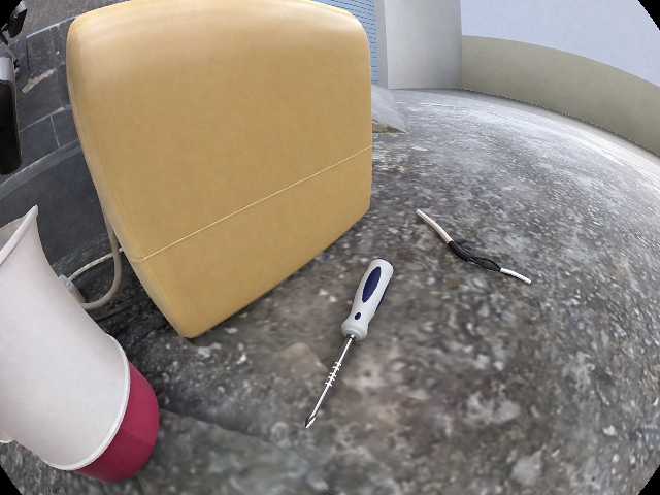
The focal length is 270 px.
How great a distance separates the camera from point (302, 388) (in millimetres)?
227

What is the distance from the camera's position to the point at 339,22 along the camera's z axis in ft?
0.828

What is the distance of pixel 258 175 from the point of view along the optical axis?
0.247 meters

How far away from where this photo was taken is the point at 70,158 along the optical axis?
38.8cm

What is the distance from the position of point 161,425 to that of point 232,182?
244mm

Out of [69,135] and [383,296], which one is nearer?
[383,296]

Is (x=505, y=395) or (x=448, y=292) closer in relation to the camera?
(x=505, y=395)

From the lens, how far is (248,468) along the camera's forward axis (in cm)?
16.3

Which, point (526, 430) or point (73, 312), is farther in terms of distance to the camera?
point (526, 430)

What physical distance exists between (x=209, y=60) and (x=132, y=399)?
0.928 feet

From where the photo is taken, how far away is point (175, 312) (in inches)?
9.23

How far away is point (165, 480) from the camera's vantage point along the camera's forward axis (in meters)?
0.142

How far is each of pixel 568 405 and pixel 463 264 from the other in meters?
0.236

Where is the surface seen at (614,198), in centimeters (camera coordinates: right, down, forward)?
(93.1, -16.1, 53.2)

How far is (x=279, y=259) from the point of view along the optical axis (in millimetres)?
314

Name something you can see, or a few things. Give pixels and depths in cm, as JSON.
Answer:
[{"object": "yellow heater", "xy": [285, 149], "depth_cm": 25.9}, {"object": "black white cable", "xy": [422, 216], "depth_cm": 44.5}]

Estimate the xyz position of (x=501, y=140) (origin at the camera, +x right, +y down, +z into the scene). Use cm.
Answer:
(75.5, -46.9, 97.0)

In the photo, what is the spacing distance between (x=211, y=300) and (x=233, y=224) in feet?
0.277
